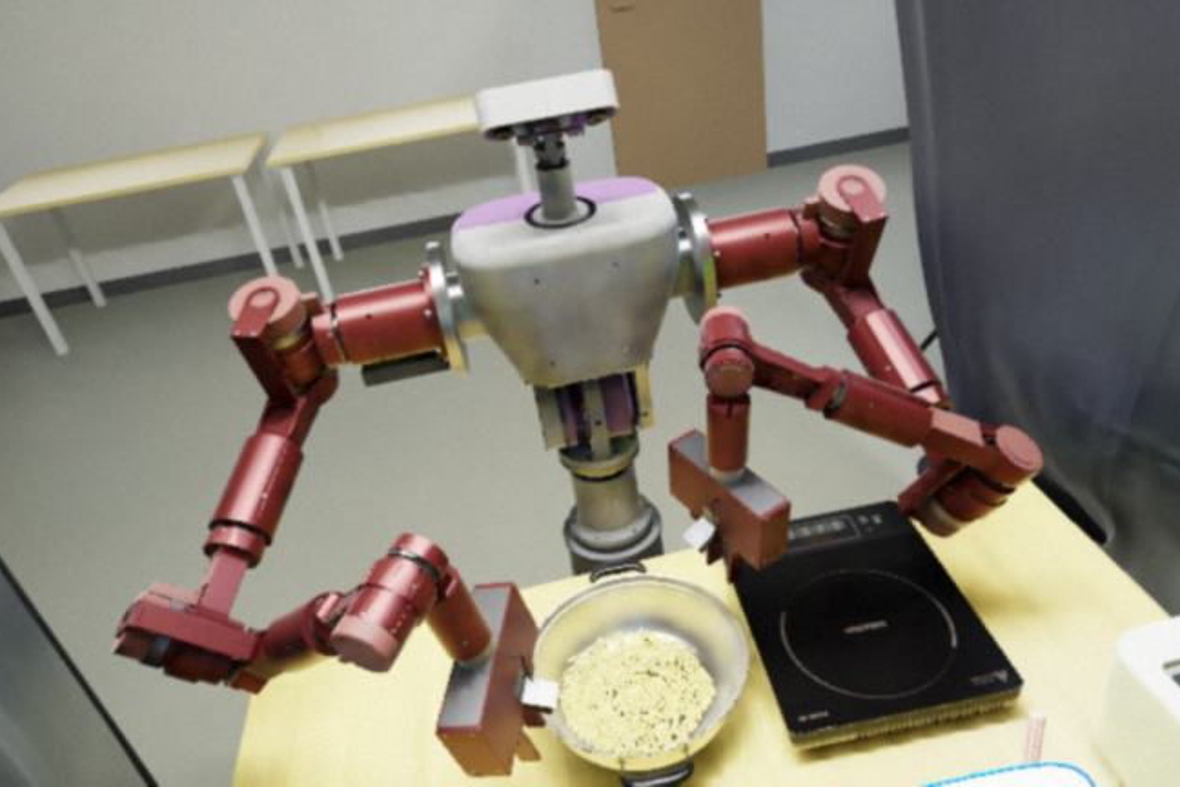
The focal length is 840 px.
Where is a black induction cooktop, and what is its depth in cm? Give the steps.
Pixel: (860, 627)
Endpoints: (761, 665), (961, 590)
Size in the image = √((961 − 761)² + (665 − 590)²) = 214 px
Real size ≈ 28.3 cm
Depth = focal length × real size / size in the image = 840 × 28.3 / 214 = 111.1 cm
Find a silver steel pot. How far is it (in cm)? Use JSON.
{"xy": [711, 638], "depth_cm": 110.2}
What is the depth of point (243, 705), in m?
2.085
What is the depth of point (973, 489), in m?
0.975
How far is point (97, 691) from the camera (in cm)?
219.3
